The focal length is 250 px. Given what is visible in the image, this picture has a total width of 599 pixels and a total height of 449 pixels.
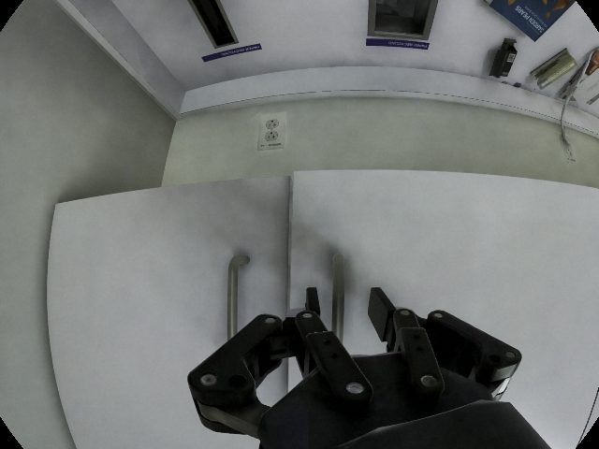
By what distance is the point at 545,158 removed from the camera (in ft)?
1.529

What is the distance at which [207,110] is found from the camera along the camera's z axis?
2.141 feet

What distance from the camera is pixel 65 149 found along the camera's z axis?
308mm

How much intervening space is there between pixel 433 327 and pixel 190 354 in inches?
8.31

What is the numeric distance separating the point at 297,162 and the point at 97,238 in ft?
1.496

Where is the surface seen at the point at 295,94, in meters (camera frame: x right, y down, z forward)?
(-0.011, -0.351, 0.601)

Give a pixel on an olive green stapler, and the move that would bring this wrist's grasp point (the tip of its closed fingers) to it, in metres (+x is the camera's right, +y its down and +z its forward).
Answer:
(534,77), offset (0.717, -0.520, 0.249)

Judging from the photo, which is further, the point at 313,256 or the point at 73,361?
the point at 73,361

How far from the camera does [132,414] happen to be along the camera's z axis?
192 millimetres

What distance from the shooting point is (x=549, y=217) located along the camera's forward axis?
0.163m

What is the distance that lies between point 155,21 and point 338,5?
1.453 ft

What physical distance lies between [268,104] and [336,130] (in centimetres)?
21.5

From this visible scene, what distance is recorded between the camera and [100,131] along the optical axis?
396 mm

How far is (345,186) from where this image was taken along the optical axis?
0.200 meters

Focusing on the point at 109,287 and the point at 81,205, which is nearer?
the point at 109,287

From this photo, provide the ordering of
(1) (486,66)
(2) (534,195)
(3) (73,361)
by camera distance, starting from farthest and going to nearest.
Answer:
(1) (486,66)
(3) (73,361)
(2) (534,195)

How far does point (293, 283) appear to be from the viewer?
19.0 cm

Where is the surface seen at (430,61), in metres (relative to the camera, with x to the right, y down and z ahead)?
(0.373, -0.464, 0.518)
